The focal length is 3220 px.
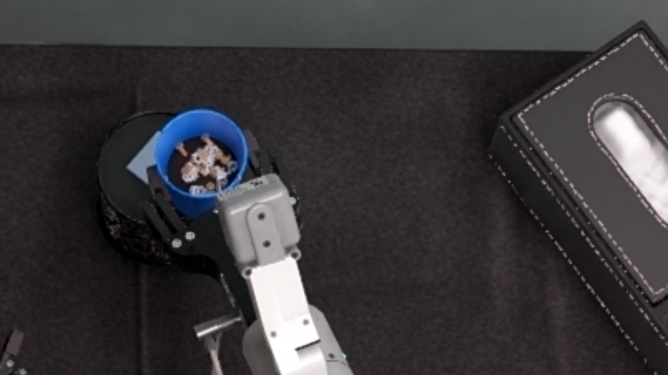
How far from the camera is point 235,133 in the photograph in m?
2.140

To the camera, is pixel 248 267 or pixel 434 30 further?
pixel 434 30

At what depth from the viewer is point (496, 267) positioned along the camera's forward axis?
91.55 inches

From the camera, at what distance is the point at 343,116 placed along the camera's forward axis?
235.3cm

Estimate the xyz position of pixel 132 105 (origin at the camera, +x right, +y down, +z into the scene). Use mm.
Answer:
(-147, -60, 2348)

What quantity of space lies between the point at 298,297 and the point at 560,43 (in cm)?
119.2

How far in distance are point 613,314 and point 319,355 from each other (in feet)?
1.252

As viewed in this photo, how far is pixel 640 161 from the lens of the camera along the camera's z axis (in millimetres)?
2278

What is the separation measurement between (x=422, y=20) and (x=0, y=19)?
406mm

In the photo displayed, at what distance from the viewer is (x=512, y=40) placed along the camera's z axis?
3119mm

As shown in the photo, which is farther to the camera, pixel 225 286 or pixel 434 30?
pixel 434 30

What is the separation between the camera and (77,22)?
3099 mm

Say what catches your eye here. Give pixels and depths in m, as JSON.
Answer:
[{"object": "blue cup", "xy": [213, 121], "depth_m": 2.147}]

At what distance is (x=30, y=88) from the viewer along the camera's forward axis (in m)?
2.348

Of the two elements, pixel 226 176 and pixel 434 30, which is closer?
pixel 226 176

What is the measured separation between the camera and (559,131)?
225.7 centimetres

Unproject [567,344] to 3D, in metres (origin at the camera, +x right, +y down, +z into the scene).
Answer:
(0.167, 0.112, 2.312)

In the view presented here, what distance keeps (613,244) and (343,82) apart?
253mm
